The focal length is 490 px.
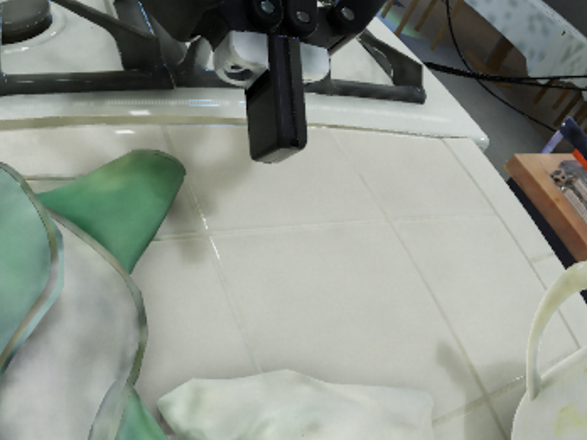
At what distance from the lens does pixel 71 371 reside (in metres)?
0.125

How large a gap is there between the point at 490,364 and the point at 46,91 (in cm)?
28.9

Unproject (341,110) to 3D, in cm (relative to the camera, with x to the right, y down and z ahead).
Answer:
(3.5, -7.9, 34.7)

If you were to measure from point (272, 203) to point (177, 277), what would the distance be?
0.233ft

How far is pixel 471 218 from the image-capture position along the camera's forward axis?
31.6 centimetres

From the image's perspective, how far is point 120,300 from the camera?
16.0cm

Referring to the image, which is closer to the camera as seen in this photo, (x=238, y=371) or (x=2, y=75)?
(x=238, y=371)

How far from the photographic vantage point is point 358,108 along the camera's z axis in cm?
36.5

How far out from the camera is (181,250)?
205mm

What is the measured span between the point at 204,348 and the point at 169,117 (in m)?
0.143

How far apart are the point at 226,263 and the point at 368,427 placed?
96mm

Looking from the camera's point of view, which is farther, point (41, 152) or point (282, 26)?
point (41, 152)

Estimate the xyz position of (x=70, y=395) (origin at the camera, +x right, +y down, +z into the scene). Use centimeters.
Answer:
(-6.1, 4.8, 11.9)

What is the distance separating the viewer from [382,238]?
26.2 centimetres

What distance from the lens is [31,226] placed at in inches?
5.70

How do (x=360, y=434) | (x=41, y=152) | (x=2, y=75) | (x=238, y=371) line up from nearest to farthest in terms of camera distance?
(x=360, y=434) → (x=238, y=371) → (x=41, y=152) → (x=2, y=75)

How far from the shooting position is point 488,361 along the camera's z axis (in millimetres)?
234
